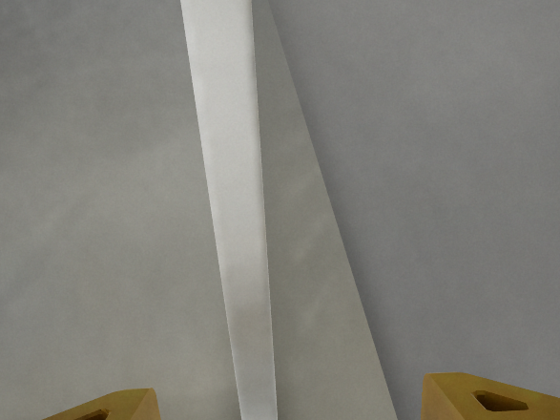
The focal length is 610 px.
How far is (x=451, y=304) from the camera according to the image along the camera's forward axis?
0.21 meters

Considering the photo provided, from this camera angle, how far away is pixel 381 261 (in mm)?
223

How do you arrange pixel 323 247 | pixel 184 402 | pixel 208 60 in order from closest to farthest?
pixel 208 60 < pixel 184 402 < pixel 323 247

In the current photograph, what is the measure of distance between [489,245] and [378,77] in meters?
0.12

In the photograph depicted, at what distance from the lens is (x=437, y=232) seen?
23.2 cm

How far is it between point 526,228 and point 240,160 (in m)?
0.18

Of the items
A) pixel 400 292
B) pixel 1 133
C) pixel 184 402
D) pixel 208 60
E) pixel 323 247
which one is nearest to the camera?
pixel 208 60

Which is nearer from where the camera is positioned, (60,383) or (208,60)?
(208,60)

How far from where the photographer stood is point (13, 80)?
0.27 meters

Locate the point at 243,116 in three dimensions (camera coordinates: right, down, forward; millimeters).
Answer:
(-4, -11, 69)

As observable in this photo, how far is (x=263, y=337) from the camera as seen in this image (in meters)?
0.10

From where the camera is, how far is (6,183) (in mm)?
221

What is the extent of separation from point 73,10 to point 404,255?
0.728 ft

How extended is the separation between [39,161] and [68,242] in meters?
0.05

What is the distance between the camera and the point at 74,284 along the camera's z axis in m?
0.18

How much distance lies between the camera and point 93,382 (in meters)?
0.16

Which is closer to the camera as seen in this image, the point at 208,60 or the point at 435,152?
the point at 208,60

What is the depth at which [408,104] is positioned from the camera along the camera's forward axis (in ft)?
0.95

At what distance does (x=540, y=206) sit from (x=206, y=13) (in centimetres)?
20.9

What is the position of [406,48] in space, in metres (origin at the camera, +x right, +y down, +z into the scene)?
(0.067, -0.085, 0.323)

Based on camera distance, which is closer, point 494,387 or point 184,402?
point 494,387

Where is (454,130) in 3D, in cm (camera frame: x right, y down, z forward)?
(7.7, -3.5, 27.4)

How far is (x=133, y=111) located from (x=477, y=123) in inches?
5.95
